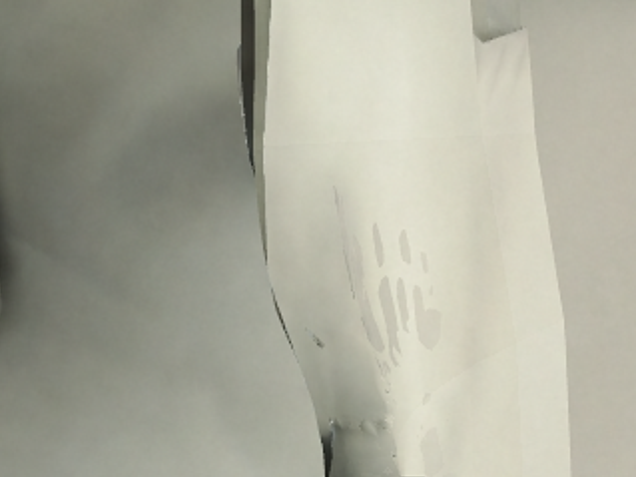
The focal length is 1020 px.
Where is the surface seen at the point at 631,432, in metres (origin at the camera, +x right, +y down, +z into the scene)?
(0.102, 0.063, 0.331)

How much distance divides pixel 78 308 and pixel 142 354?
26 mm

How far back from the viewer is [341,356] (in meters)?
0.136

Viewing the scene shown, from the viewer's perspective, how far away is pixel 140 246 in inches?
13.08

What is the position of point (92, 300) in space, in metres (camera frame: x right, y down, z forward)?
(-0.074, 0.020, 0.333)

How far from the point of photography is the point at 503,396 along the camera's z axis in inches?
7.44

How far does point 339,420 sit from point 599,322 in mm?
218

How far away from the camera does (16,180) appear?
1.091 ft

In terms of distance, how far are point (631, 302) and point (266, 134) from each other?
226 mm

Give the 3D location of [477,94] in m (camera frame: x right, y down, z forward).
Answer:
(0.030, -0.026, 0.194)

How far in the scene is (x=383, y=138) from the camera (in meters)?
0.162

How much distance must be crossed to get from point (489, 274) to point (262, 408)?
16.0 centimetres

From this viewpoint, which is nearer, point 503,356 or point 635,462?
point 503,356

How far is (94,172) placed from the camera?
0.332 metres

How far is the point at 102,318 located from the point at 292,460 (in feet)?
0.255

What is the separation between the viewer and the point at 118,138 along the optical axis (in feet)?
1.089

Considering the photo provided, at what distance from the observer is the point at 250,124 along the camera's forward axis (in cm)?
14.6

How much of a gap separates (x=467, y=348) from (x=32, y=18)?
21.5cm

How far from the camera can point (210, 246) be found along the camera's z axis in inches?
13.07
